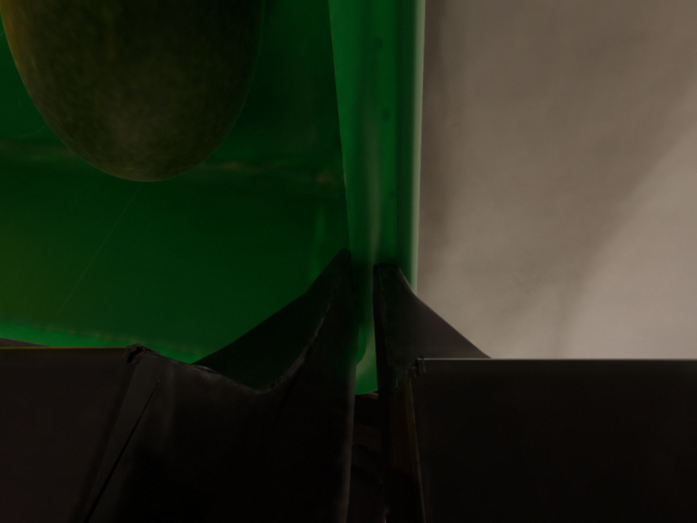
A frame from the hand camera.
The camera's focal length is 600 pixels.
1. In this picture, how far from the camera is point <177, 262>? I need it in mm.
Around 189mm
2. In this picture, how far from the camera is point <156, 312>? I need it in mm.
Around 180mm
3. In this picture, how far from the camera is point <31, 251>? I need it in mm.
Around 198mm
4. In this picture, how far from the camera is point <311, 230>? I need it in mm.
Around 189mm
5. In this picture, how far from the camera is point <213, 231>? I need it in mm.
Around 193mm
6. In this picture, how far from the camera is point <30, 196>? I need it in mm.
Around 210mm
